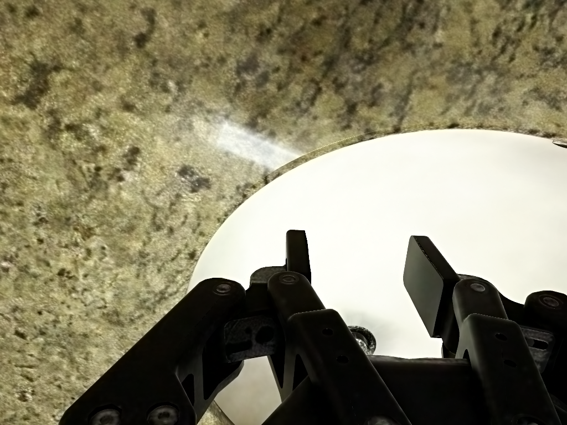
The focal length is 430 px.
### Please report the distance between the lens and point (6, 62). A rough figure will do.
Its depth is about 23 cm.

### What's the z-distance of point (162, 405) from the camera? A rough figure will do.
Roughly 8 cm.

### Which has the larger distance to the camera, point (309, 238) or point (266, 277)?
The more distant is point (309, 238).

